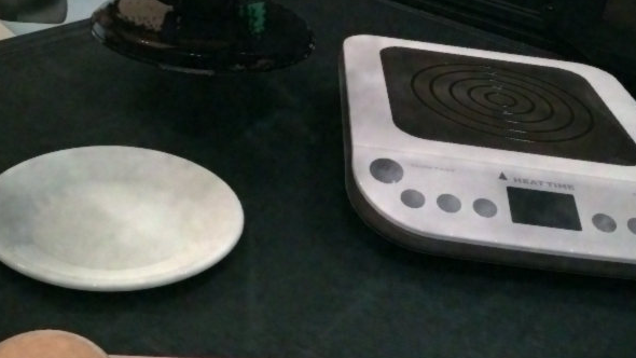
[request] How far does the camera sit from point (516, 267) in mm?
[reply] around 324 mm
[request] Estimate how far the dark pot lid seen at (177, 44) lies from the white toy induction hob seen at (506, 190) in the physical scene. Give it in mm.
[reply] around 159 mm
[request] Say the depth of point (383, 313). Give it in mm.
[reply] around 286 mm
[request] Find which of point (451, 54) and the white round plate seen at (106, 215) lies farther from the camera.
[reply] point (451, 54)
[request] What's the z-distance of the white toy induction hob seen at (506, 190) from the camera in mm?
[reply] around 319 mm
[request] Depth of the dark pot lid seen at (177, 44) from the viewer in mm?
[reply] around 360 mm
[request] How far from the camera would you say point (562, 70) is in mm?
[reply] around 441 mm
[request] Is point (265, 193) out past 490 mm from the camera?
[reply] no
